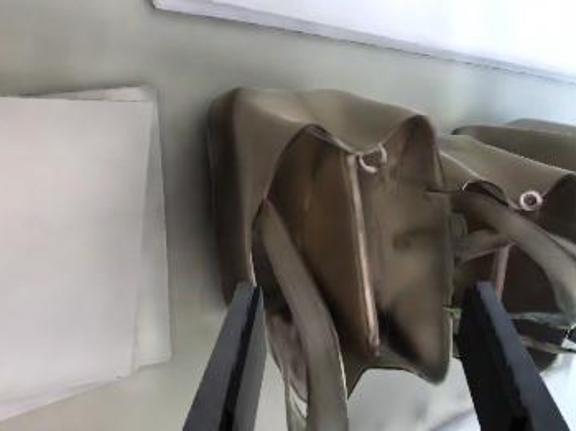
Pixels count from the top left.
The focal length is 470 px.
Which way, and how far, should the hand shift sideways to be centered on the surface at (x=502, y=267)? Tell me briefly.
Answer:
16.8 cm to the right or so.
Right or left: which way to slide the gripper toward the surface at (x=122, y=282)? Answer in a sentence.
Answer:
That's left.
